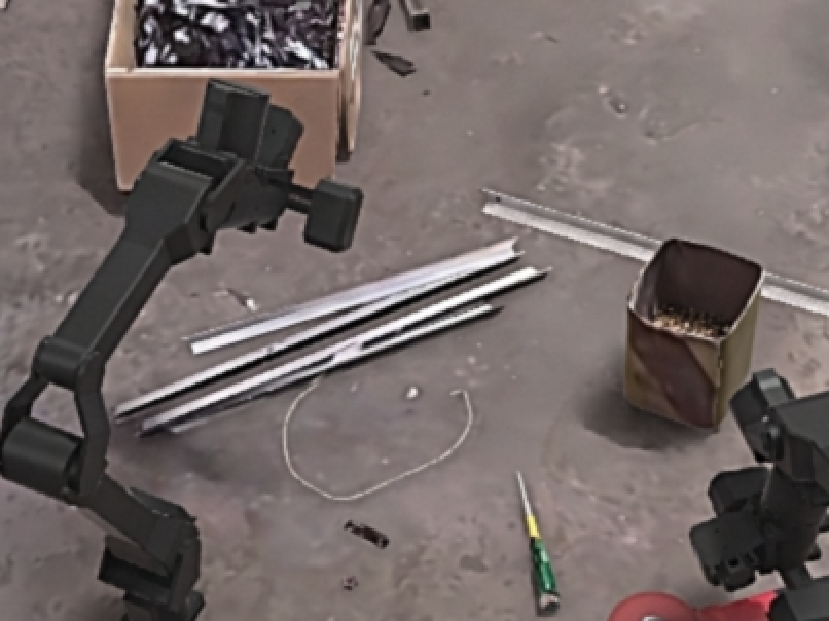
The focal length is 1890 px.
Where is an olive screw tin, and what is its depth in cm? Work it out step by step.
Pixel: (696, 393)
Opposite edges: (661, 415), (716, 248)
Span in pixels = sqrt((716 - 661)^2 + (415 - 248)^2) = 176 px
Actual span: about 18.2 cm
Depth = focal length * actual span / span in pixels = 1890 * 18.2 / 176 = 195.4 cm
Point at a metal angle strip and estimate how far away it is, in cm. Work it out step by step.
Pixel: (356, 293)
Opposite edges: (191, 346), (512, 248)
Span in pixels = sqrt((512 - 191)^2 + (346 - 248)^2) = 336 px
Actual span: about 38.1 cm
Depth = focal length * actual span / span in pixels = 1890 * 38.1 / 336 = 214.3 cm
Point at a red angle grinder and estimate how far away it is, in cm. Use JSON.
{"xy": [644, 619], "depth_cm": 176.2}
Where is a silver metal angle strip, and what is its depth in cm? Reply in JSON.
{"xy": [614, 235], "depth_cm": 214.1}
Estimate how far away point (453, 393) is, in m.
2.037
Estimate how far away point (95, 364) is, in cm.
153.9
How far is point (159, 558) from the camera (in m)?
1.770
